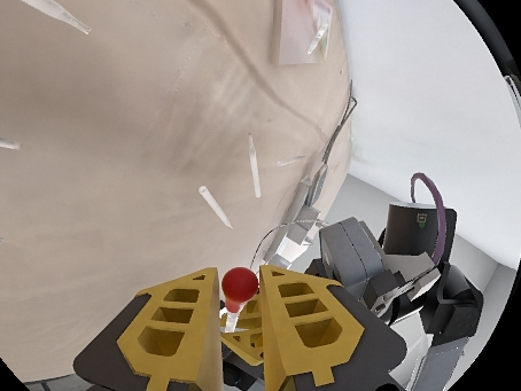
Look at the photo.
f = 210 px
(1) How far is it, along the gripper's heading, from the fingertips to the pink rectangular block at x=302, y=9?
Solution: 13.3 centimetres
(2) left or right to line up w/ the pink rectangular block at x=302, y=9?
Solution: right
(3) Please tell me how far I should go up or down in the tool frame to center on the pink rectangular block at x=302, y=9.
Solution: up: 17.6 centimetres
